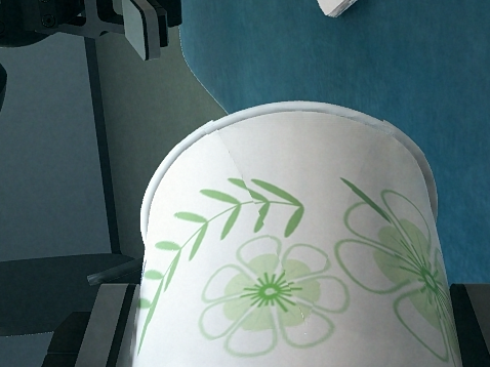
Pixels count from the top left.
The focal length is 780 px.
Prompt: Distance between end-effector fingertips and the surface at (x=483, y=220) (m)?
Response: 0.268

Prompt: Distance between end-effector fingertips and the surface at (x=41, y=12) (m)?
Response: 0.264

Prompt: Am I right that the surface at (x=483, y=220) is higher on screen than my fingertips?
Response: yes

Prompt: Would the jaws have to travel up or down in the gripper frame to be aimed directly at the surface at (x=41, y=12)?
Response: down

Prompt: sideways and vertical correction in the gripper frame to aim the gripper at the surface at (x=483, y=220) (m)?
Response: right 0.104, down 0.119

